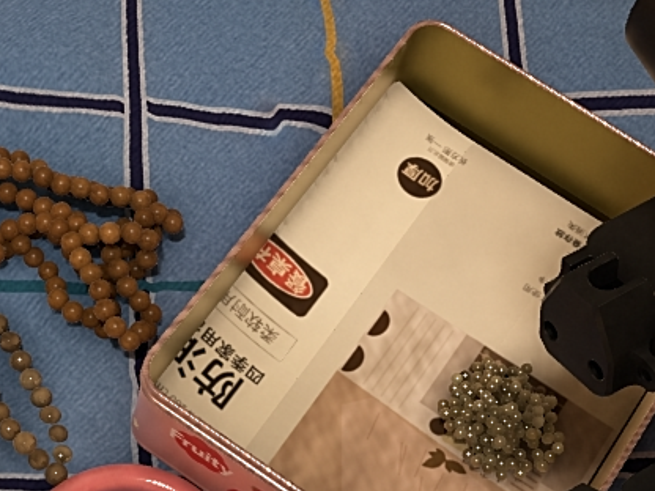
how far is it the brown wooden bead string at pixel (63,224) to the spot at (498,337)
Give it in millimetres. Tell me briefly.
Approximately 173mm.
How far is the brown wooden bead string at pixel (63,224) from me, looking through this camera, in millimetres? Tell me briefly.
Somewhere near 611mm.
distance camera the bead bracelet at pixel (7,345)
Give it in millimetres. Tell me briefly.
Maybe 603mm.
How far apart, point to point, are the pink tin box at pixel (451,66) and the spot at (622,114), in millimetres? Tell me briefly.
Just about 83mm.
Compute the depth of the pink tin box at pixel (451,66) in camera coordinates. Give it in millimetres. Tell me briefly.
674mm, roughly.
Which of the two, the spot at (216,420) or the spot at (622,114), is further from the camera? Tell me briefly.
The spot at (622,114) is the farther one.
